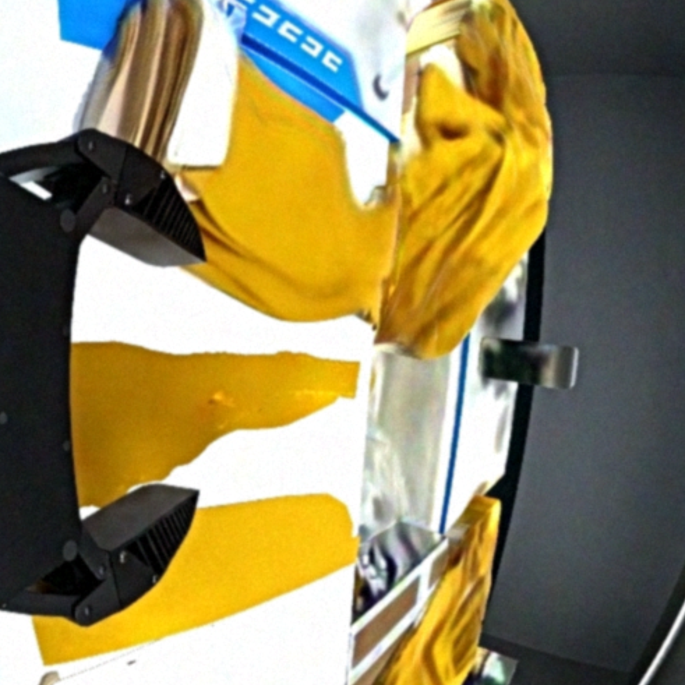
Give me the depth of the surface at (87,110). 7.0 in
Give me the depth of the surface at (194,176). 8.7 in
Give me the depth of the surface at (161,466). 10.0 in
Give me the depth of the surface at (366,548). 28.4 in
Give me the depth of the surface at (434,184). 19.8 in
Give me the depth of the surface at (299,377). 14.3 in
